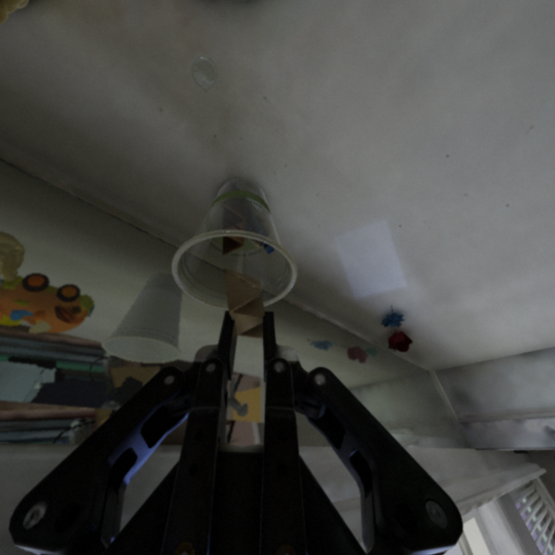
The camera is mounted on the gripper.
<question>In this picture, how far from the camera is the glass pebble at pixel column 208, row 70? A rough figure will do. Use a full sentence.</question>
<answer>The range from the camera to the glass pebble at pixel column 208, row 70 is 14 centimeters.</answer>
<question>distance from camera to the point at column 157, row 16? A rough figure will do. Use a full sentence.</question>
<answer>The z-distance from the camera to the point at column 157, row 16 is 12 centimeters.</answer>
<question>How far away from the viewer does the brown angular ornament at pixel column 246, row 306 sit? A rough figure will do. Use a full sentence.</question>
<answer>In this image, the depth of the brown angular ornament at pixel column 246, row 306 is roughly 13 centimeters.</answer>
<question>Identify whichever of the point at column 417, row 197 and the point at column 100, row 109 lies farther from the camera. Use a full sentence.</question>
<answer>Depth comparison of the point at column 417, row 197 and the point at column 100, row 109: the farther is the point at column 417, row 197.</answer>
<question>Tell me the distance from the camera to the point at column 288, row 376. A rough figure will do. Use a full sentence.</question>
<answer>Measured from the camera, the point at column 288, row 376 is 10 centimeters away.</answer>
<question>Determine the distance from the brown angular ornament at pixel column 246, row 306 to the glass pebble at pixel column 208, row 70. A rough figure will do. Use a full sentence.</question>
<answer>From the brown angular ornament at pixel column 246, row 306 to the glass pebble at pixel column 208, row 70 it is 17 centimeters.</answer>
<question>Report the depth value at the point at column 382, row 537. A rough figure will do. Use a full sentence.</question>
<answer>The range from the camera to the point at column 382, row 537 is 8 centimeters.</answer>
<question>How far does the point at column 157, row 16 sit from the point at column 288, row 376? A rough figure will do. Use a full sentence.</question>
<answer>The distance of the point at column 288, row 376 from the point at column 157, row 16 is about 23 centimeters.</answer>
